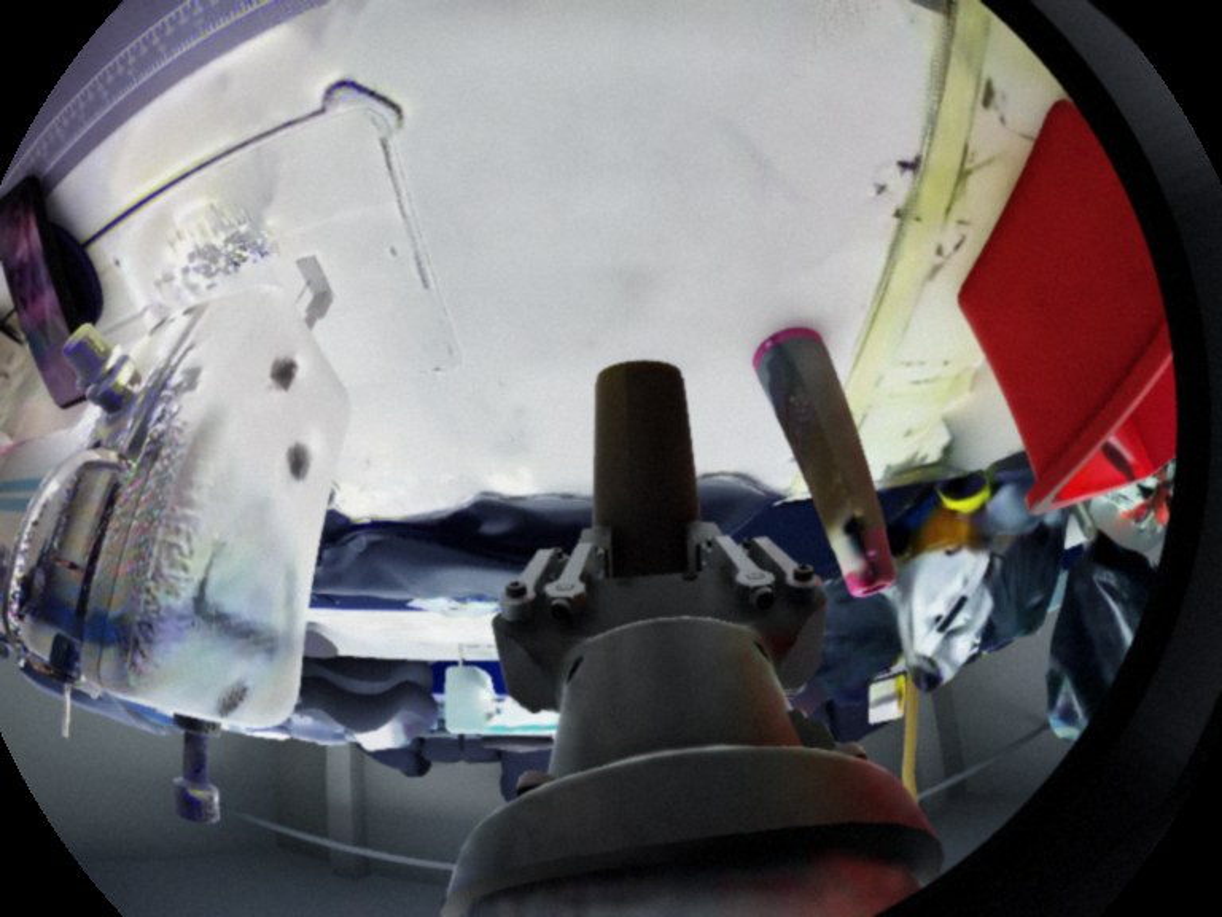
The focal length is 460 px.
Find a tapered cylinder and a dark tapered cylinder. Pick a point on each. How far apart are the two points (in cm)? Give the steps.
Tapered cylinder: pixel (852, 529), depth ≈ 21.3 cm
Dark tapered cylinder: pixel (635, 427), depth ≈ 20.6 cm
Gap in the image plane ≈ 12.3 cm
Depth gap = 21.3 − 20.6 = 0.7 cm
Distance = √(gap in the image plane² + depth gap²) = √(12.3² + 0.7²) = 12.3 cm
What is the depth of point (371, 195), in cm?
17.6
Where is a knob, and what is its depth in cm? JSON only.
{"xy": [97, 355], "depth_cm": 8.6}
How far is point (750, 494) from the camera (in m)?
0.439
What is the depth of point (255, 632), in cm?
11.4
